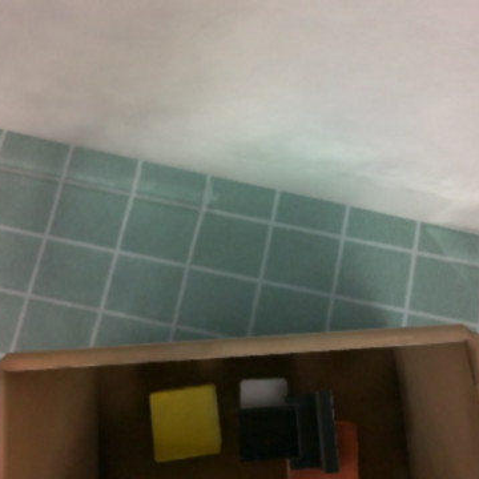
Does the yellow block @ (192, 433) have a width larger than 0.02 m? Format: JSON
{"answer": true}
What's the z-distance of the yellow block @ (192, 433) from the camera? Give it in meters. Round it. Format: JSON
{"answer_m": 0.30}
